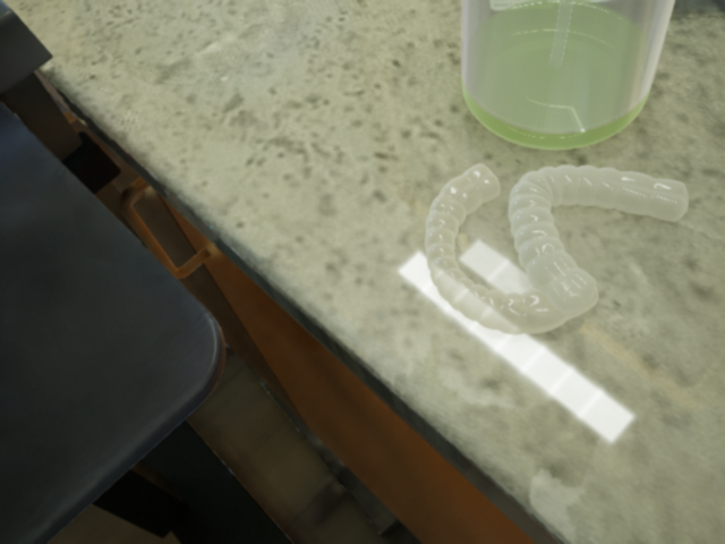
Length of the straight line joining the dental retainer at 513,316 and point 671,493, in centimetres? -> 7.0
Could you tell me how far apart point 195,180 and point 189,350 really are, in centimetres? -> 7.6
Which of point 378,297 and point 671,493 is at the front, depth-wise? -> point 671,493
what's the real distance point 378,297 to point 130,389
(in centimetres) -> 9.8
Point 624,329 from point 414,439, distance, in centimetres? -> 20.3
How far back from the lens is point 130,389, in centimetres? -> 25.4
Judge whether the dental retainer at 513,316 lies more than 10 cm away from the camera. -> yes
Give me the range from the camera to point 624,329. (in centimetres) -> 23.2
